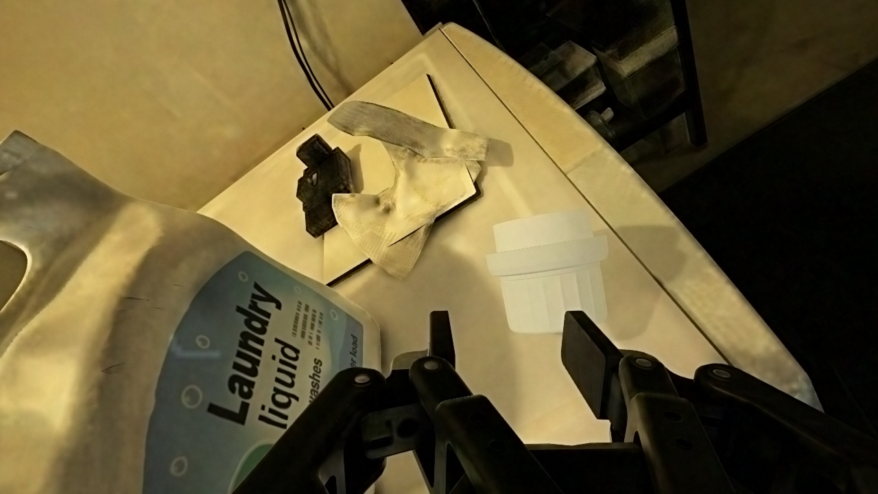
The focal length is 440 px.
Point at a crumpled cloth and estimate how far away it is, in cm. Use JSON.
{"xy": [417, 178], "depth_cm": 46.4}
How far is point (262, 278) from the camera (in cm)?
27.7
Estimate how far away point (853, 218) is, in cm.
114.6
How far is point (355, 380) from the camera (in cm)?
11.1
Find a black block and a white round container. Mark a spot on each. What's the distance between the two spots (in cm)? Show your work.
Black block: pixel (322, 169), depth ≈ 55.0 cm
White round container: pixel (544, 278), depth ≈ 23.8 cm
Gap in the image plane ≈ 23.5 cm
Depth gap = 55.0 - 23.8 = 31.2 cm
Total distance = √(gap in the image plane² + depth gap²) = √(23.5² + 31.2²) = 39.1 cm
